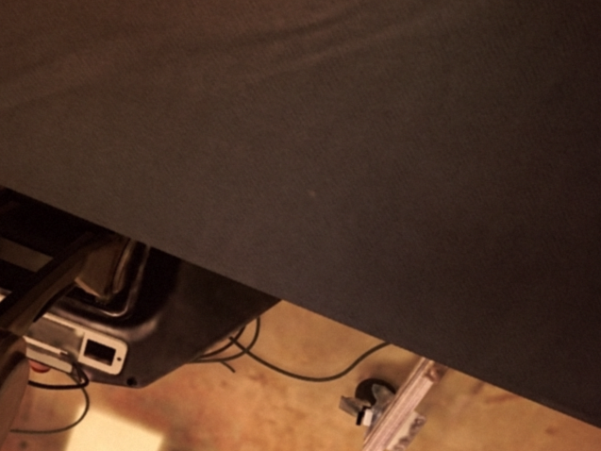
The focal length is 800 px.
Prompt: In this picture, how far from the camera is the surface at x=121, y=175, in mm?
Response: about 244 millimetres

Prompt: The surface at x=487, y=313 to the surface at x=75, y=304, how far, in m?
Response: about 0.845 metres

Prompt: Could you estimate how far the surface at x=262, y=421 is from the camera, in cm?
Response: about 151.6 centimetres

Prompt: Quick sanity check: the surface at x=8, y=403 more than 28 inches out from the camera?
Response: nope

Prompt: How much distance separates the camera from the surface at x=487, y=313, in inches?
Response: about 9.8 inches

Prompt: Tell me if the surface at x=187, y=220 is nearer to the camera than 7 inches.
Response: nope

